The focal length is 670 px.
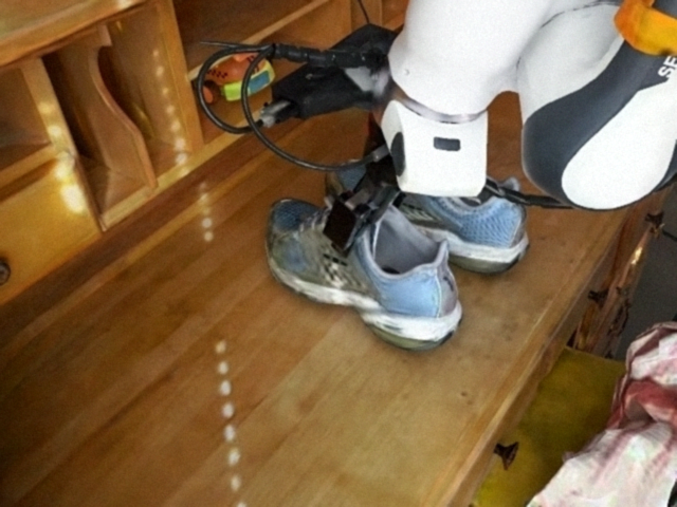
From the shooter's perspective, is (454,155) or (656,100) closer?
(656,100)

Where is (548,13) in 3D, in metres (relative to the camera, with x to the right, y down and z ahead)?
(0.138, -0.158, 0.439)

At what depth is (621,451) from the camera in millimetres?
505

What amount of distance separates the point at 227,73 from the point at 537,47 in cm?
39.1

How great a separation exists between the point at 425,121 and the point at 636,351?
28.3 cm

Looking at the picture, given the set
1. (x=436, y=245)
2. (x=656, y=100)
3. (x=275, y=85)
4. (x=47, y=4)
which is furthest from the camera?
(x=436, y=245)

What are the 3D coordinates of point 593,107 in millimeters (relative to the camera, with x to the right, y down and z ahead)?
(146, -84, 382)

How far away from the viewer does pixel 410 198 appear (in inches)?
29.67

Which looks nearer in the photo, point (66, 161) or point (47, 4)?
point (47, 4)

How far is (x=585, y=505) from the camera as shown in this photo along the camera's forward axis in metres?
0.493

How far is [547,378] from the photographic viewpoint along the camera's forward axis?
911mm

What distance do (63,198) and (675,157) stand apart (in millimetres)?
459

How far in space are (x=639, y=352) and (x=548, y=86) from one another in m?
0.279

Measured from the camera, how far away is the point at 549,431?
85.1 cm

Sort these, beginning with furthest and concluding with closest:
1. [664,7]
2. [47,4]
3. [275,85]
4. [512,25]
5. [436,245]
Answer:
[436,245]
[275,85]
[47,4]
[512,25]
[664,7]

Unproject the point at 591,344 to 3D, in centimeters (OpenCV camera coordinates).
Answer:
(42.6, 15.4, 112.3)

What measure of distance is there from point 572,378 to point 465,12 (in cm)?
63.9

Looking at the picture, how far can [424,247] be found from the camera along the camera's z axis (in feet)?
2.221

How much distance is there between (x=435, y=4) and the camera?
0.430m

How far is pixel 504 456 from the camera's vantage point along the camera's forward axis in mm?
682

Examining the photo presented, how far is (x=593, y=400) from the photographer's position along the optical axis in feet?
2.920

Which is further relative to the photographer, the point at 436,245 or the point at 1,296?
the point at 436,245

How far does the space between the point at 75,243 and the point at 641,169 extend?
1.483 feet
